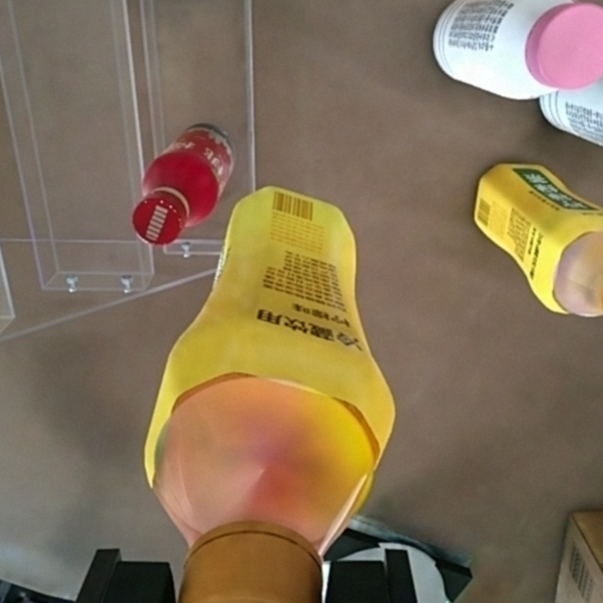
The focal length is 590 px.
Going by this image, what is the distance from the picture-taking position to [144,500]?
656mm

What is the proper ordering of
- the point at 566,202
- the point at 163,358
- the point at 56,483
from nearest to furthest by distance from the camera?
the point at 566,202 < the point at 163,358 < the point at 56,483

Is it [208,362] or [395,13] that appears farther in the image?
[395,13]

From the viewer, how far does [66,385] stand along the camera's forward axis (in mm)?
591

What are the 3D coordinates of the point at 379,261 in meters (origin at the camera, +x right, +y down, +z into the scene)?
(0.071, -0.036, 0.535)

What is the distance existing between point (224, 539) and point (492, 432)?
554 mm

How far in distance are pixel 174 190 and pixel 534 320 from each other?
378 mm

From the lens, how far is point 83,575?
0.707m

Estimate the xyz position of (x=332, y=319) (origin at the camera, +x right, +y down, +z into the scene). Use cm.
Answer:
(0.9, 0.5, 17.5)

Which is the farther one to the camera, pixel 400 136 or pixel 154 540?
pixel 154 540

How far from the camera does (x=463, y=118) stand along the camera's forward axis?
48.1 centimetres

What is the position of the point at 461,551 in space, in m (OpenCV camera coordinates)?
(0.188, 0.294, 0.691)

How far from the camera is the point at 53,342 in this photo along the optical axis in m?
0.570

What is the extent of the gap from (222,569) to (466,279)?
470mm

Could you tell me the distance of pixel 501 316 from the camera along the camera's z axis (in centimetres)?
55.8

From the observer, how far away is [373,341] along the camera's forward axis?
57.0cm

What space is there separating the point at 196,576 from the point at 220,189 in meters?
0.317

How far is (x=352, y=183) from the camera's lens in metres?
0.504

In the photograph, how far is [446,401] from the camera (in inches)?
23.62

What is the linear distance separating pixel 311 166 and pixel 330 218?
0.794ft

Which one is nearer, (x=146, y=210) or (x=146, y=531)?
(x=146, y=210)

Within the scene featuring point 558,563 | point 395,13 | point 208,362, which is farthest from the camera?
point 558,563

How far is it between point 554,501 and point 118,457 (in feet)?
1.585
